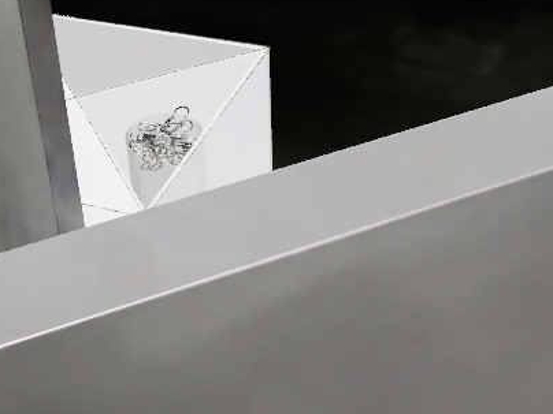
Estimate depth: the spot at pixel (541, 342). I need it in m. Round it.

about 0.20 m

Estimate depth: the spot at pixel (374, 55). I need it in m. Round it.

about 0.87 m

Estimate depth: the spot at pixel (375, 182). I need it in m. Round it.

about 0.17 m

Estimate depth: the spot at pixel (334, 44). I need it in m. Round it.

about 0.89 m

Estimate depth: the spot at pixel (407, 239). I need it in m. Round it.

about 0.17 m

